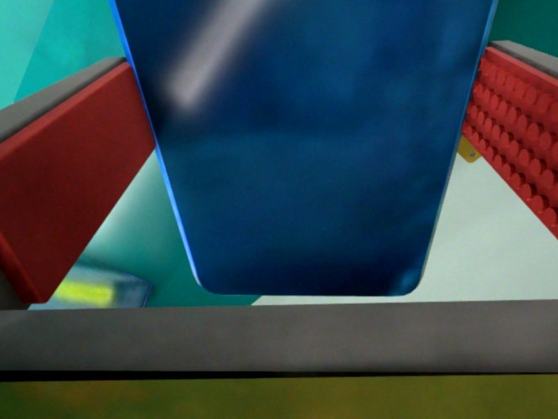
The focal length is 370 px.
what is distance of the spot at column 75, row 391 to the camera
2.1 cm from the camera.
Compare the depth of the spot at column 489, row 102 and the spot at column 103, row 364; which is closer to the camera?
the spot at column 103, row 364
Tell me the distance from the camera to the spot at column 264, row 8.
Depth: 7.6 cm.
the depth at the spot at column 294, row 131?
About 9.4 cm.
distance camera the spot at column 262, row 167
Somewhere near 10.1 cm.
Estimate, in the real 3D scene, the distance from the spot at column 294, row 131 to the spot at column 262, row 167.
About 1.4 cm apart.
